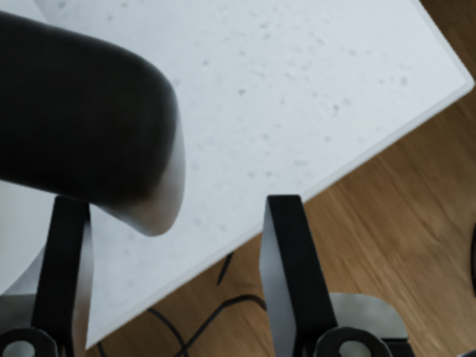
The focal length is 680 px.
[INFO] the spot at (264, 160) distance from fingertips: 13.9 cm
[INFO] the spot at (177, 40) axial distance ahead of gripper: 15.0 cm
